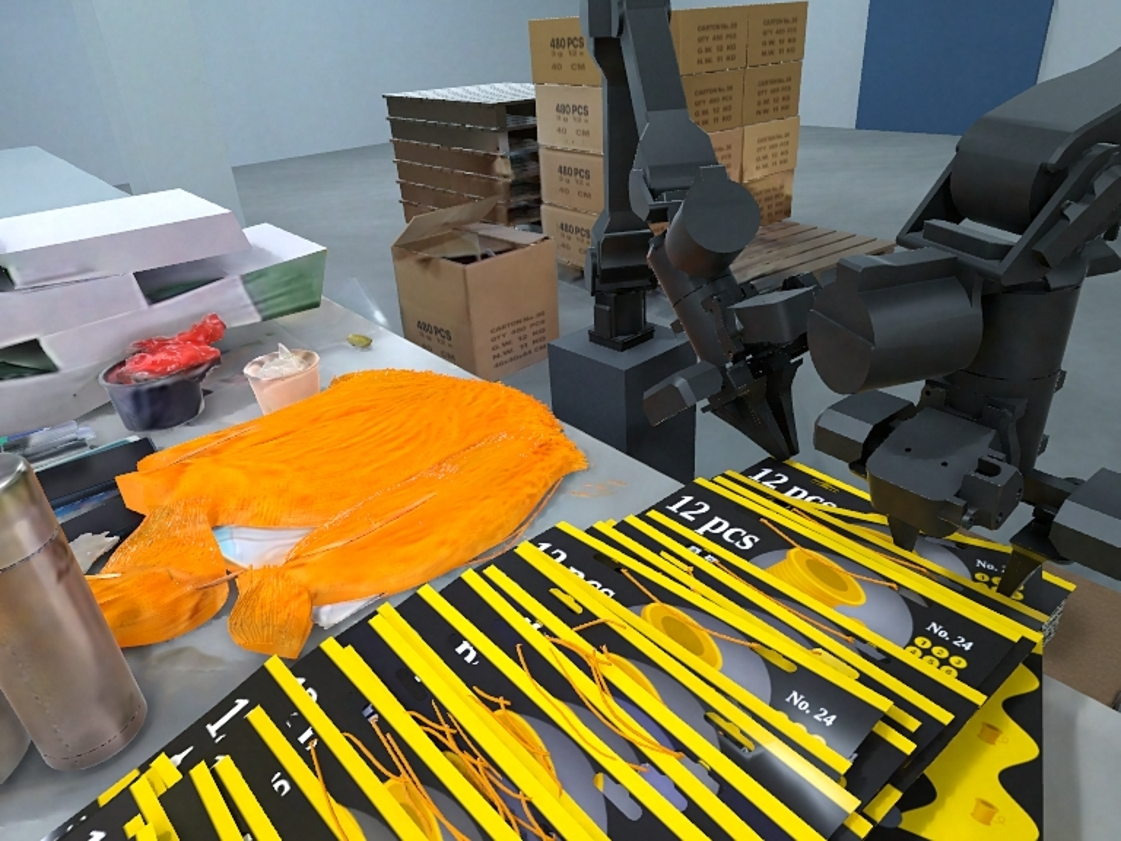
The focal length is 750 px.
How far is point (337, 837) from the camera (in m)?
0.320
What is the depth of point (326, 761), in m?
0.351
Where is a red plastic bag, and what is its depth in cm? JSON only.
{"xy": [145, 368], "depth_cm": 80.7}
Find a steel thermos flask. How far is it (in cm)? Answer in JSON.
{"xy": [69, 708], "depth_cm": 42.1}
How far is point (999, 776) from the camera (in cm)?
35.9
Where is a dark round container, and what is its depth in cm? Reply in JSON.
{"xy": [142, 415], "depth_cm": 81.1}
